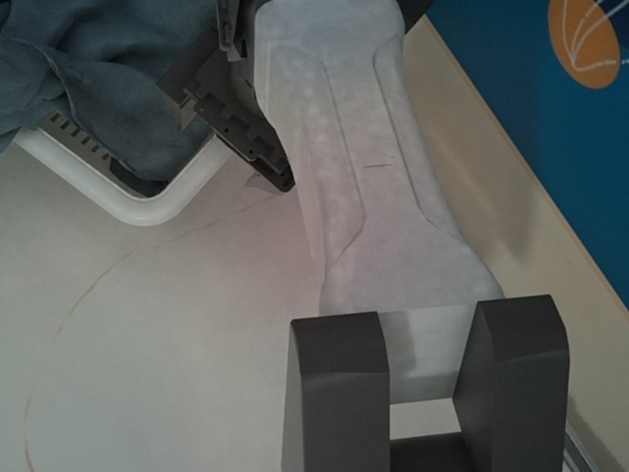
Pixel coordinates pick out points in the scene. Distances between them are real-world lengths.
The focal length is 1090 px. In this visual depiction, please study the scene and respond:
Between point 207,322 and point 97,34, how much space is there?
228 millimetres

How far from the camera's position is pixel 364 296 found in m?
0.368

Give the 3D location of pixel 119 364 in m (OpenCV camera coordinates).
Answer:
(-0.141, 0.092, 0.788)

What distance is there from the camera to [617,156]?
25.49 inches

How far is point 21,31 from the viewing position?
0.778 meters

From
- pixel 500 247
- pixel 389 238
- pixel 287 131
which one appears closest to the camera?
pixel 389 238

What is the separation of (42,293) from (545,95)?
15.18 inches

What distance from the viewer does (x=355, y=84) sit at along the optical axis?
1.454ft

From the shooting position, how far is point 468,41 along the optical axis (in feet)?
2.445

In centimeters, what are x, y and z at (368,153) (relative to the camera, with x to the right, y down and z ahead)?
(2.1, -3.1, 41.6)

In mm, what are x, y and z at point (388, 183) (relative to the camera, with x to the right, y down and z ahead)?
(27, -19, 405)

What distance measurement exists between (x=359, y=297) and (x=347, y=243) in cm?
2.6

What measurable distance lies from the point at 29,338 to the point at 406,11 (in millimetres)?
358

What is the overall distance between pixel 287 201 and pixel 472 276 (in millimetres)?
484

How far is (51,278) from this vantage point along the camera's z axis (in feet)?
2.649

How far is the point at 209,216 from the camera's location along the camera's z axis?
0.840 m

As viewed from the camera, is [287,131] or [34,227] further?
[34,227]

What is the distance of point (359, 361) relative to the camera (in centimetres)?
34.8

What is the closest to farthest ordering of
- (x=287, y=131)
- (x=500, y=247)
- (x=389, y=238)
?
(x=389, y=238) < (x=287, y=131) < (x=500, y=247)

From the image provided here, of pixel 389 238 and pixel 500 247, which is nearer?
pixel 389 238

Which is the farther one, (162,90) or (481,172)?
(481,172)

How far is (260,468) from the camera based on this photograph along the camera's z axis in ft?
2.530

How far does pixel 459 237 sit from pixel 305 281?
44.2cm
